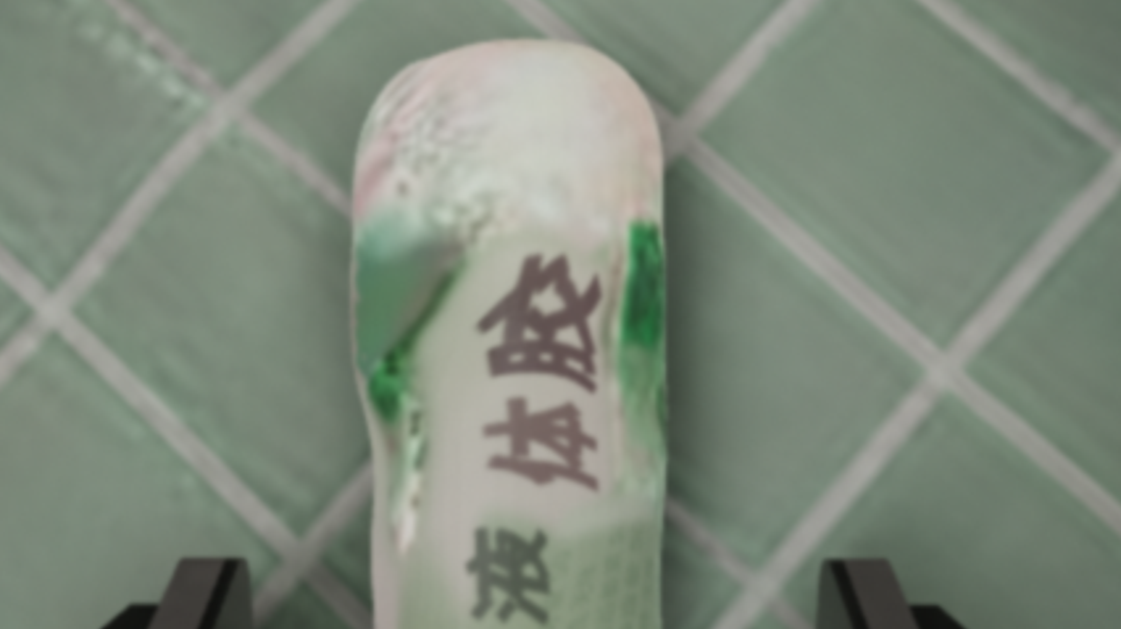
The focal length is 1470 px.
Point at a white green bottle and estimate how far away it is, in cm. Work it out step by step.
Pixel: (485, 546)
Edge pixels: (371, 447), (665, 445)
Span in the image = sqrt((665 - 371)^2 + (447 - 445)^2) = 294 px
Actual span ≈ 3.4 cm
Distance from the camera = focal length * actual span / span in the image = 1470 * 3.4 / 294 = 17.0 cm
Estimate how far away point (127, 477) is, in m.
0.192
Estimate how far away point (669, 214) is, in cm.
19.8
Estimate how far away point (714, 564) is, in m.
0.190
